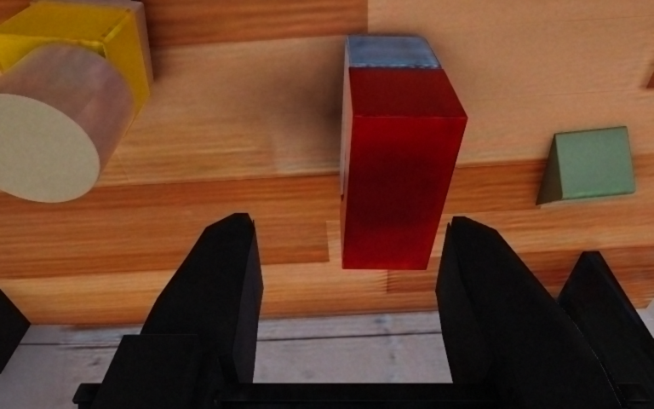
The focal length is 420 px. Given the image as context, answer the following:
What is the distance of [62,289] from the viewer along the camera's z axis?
242 millimetres

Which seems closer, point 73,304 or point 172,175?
point 172,175

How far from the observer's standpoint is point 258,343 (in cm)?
25.0

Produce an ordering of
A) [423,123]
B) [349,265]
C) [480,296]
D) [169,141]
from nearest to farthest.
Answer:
[480,296]
[423,123]
[349,265]
[169,141]

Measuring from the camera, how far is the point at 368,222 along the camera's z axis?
130 mm

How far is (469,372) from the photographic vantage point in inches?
3.23

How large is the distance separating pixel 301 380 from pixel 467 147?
151 mm

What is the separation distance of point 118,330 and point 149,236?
8.6 centimetres

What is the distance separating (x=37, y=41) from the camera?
0.353 feet

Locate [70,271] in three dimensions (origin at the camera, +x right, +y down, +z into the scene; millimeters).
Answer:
(-142, 37, 232)

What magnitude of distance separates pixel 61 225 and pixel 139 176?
2.19 inches

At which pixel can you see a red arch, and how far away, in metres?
(406,189), 0.122 metres

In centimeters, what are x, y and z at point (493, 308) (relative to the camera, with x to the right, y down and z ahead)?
(3.1, 1.9, 7.8)

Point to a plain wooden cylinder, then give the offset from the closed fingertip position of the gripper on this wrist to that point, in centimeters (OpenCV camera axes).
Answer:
(41, 141), offset (-6.9, -2.5, -1.4)

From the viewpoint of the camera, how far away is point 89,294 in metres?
0.24

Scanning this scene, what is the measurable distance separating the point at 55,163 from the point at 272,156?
0.315ft

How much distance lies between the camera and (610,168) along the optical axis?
17.5 cm

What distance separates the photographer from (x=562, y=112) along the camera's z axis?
0.17 m

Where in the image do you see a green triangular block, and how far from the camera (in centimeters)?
(579, 165), 17.6 centimeters
